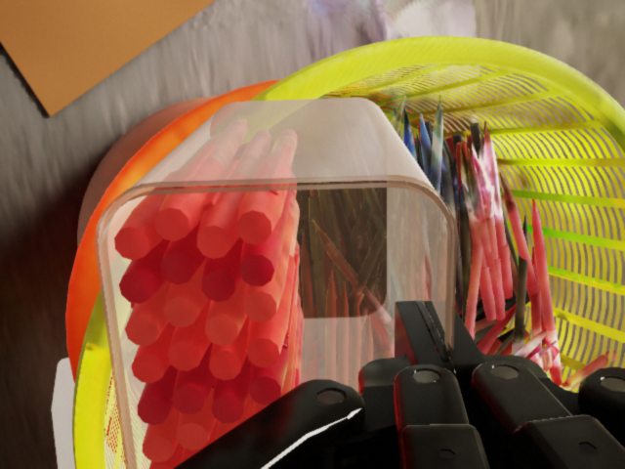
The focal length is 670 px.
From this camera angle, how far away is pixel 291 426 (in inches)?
4.34

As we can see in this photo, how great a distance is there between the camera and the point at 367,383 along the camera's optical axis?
0.134 m

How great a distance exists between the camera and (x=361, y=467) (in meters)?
0.117

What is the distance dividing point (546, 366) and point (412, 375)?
0.423 metres

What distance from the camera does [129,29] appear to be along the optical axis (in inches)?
27.34

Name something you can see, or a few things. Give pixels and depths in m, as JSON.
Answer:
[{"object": "yellow-green basket", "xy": [460, 55], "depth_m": 0.351}, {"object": "blue pen", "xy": [428, 153], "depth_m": 0.473}]

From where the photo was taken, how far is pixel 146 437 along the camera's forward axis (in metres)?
0.151

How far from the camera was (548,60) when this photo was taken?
37.8cm

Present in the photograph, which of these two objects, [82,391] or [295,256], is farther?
[82,391]

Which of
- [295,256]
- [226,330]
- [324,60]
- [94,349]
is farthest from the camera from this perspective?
[324,60]

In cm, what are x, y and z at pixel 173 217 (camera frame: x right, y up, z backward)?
(-2.8, 0.3, -13.4)

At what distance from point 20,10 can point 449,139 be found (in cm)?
43.7

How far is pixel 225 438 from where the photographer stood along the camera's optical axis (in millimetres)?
108

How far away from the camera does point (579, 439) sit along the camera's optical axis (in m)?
0.097

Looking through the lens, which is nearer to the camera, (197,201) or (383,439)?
(383,439)

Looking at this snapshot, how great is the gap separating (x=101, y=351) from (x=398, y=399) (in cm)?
22.6

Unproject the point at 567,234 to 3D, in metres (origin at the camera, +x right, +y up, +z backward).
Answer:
(0.200, 0.000, -0.524)
